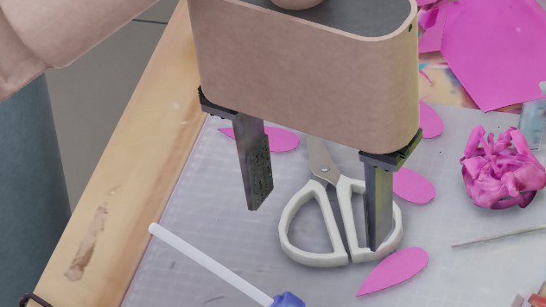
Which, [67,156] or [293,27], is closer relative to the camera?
[293,27]

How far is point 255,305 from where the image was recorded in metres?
1.697

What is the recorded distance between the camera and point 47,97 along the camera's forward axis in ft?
6.658

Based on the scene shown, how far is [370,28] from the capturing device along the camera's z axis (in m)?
1.452

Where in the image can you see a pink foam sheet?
(534, 49)

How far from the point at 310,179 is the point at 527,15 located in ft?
0.780

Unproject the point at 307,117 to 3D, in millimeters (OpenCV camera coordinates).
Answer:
(21, -22, 1516)

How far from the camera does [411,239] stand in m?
1.734

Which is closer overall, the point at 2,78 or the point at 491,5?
the point at 2,78

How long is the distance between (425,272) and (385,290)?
0.106 feet

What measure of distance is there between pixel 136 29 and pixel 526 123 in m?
1.386

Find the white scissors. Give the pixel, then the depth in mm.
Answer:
[325, 177], 1778 mm

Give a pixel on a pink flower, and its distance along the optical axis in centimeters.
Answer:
[481,168], 174.6 centimeters

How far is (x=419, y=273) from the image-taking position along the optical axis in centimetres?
170.8

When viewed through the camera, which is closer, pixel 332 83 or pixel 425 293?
pixel 332 83

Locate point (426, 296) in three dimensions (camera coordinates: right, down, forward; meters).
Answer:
(0.106, 0.099, 1.691)

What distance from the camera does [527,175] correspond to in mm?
1727

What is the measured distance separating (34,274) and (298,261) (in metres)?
0.423

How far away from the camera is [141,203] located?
178.9cm

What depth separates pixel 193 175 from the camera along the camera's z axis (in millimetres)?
1804
